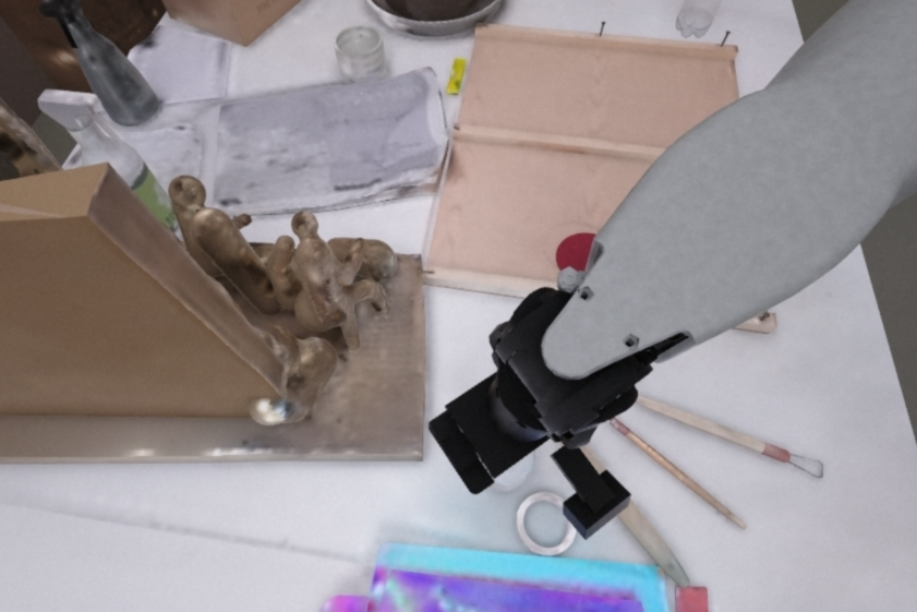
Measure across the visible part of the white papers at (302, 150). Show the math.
Physical size: about 36.5 cm
Edge pixels: (216, 164), (446, 128)
Size in the image = sqrt((446 - 216)^2 + (164 - 128)^2) = 233 px
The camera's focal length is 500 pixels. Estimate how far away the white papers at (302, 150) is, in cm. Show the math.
Depth = focal length * physical size / size in the image = 500 * 36.5 / 233 = 78.3 cm
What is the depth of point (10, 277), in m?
0.315
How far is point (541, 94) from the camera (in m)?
0.848
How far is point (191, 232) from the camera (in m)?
0.542
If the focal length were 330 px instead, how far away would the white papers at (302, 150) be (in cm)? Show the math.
Depth = focal length * physical size / size in the image = 330 * 36.5 / 233 = 51.7 cm
